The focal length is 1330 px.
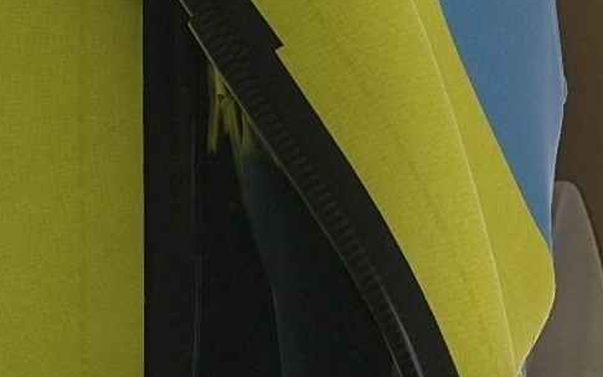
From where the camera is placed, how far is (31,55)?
0.481ft

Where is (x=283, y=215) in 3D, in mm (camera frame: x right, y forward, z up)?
(-3, 208, -4)

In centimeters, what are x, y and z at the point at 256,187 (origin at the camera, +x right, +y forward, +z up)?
(-0.7, 22.3, 0.0)

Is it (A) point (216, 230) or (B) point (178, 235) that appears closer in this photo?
(B) point (178, 235)

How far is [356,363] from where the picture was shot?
18.7cm

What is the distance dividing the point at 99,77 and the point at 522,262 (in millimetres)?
237

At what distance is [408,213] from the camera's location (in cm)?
13.7

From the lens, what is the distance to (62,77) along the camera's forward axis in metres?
0.146

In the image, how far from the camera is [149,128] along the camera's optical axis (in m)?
0.145

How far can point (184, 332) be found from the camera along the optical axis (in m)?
0.148

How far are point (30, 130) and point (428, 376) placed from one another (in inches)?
1.96

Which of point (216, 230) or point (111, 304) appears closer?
point (111, 304)

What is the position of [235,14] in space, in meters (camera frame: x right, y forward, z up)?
(-0.007, 0.140, 0.018)

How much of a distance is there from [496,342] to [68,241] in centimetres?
4.7

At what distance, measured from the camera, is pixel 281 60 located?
0.455 ft

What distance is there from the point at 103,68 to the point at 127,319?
0.027 m

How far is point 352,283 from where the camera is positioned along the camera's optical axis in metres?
0.185

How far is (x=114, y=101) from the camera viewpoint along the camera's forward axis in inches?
5.73

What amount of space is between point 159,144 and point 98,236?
0.47 inches
